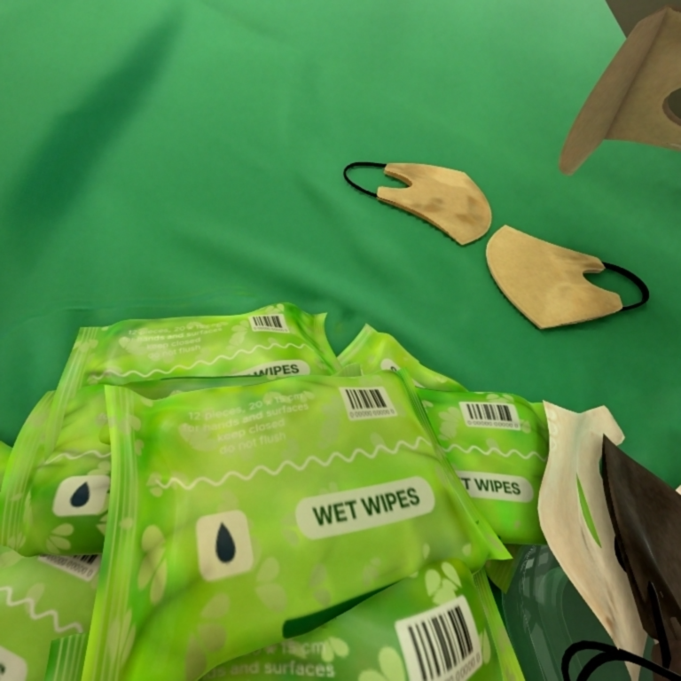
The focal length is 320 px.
- measured depth of the surface at (x=659, y=170): 43.3 cm
- measured depth of the tan mask at (x=444, y=208): 30.4 cm
- measured depth of the surface at (x=39, y=264): 21.6 cm
- measured depth of the small wipes pack at (x=105, y=350): 15.8 cm
- measured depth of the face mask at (x=570, y=652): 12.5 cm
- measured depth of the surface at (x=66, y=601): 11.3 cm
- viewer distance to the surface at (x=450, y=369): 22.4 cm
- the surface at (x=322, y=5) camera distance: 55.5 cm
